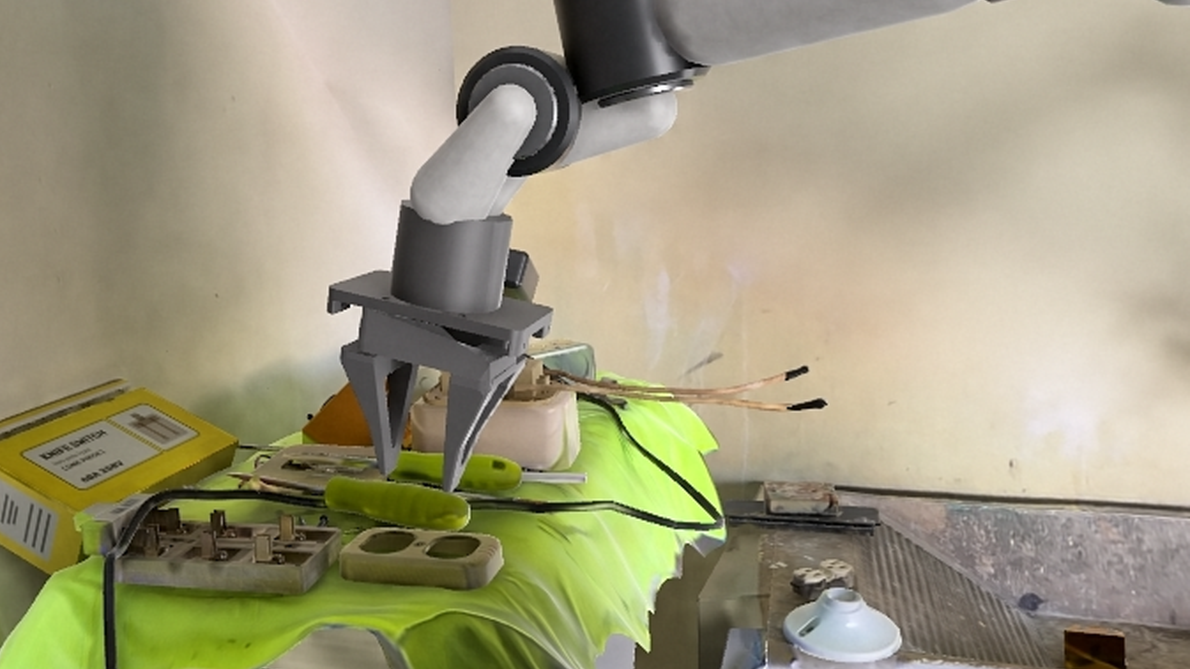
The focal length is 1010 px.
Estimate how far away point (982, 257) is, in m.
1.264
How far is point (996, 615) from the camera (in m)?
1.219
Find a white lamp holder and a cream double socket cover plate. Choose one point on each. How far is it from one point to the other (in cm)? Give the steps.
White lamp holder: at (856, 638), depth ≈ 92.2 cm
Cream double socket cover plate: at (435, 569), depth ≈ 52.8 cm
Offset across the image ≈ 38.3 cm
Depth offset = 92.2 - 52.8 = 39.4 cm
Distance = √(offset across the image² + depth offset²) = √(38.3² + 39.4²) = 54.9 cm
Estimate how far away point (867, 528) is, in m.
1.203
